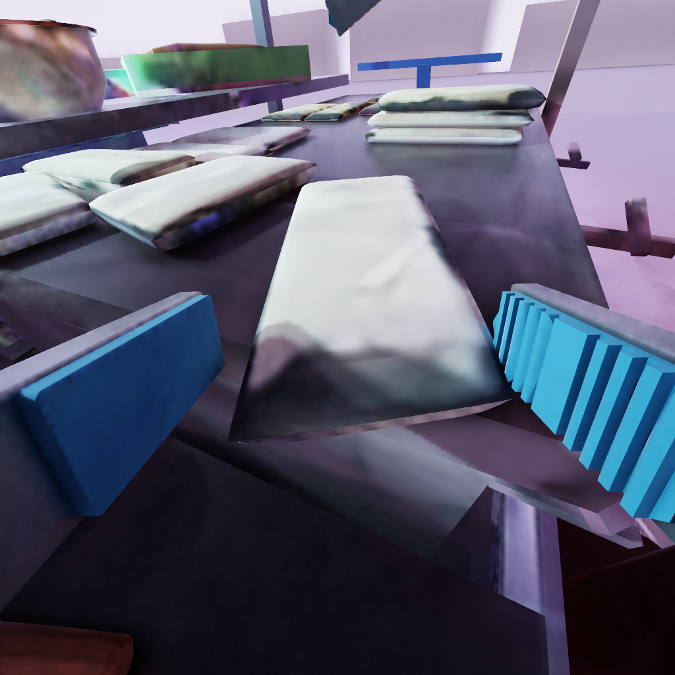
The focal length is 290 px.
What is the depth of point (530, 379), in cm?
6.1
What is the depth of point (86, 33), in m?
0.359
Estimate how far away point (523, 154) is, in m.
0.279
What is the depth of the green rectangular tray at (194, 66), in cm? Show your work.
Actual size ~ 38.2 cm
Opposite edges: (126, 73), (309, 55)
Apparent size = sqrt((309 - 126)**2 + (73 - 55)**2) = 184 px
Distance = focal length * actual size / apparent size = 290 * 38.2 / 184 = 60.2 cm
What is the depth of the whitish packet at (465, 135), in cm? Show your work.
Actual size ~ 17.0 cm
Opposite edges: (363, 136), (523, 135)
Apparent size = sqrt((523 - 363)**2 + (136 - 135)**2) = 160 px
Distance = focal length * actual size / apparent size = 290 * 17.0 / 160 = 30.8 cm
